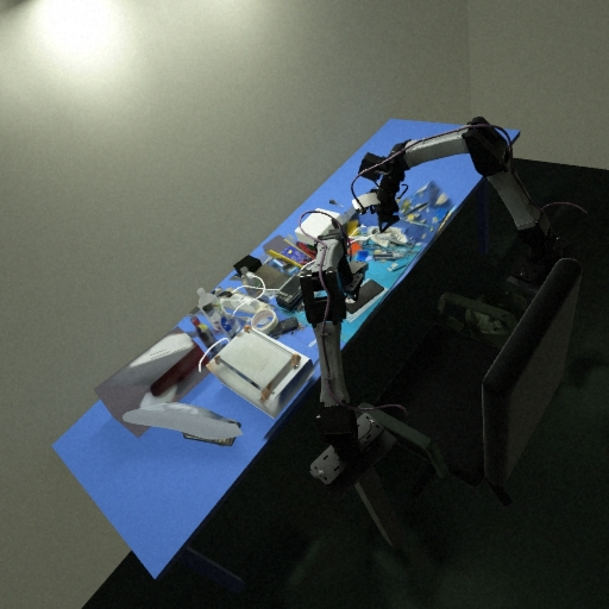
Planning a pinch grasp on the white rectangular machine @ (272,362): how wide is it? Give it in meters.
approx. 0.19 meters

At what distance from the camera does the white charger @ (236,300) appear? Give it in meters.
approx. 1.57 meters

